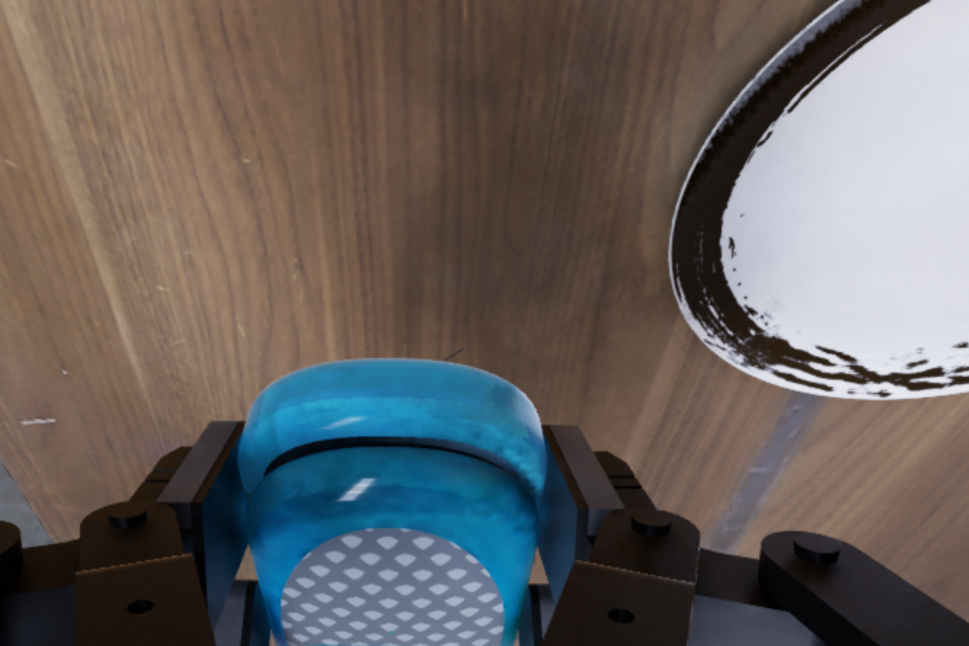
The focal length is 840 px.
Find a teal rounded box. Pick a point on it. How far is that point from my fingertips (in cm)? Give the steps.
Where the fingertips would meet: at (392, 480), depth ≈ 15.1 cm
Teal rounded box: at (450, 537), depth ≈ 13.2 cm
Forward = object depth - fingertip depth = 13.2 - 15.1 = -1.9 cm
Right of the fingertips ≈ 0.9 cm
Down from the fingertips ≈ 0.6 cm
Total distance = √(forward² + right² + down²) = √((-1.9)² + 0.9² + 0.6²) = 2.2 cm
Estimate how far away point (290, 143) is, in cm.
34.0
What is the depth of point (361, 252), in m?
0.384
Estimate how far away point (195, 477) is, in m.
0.125
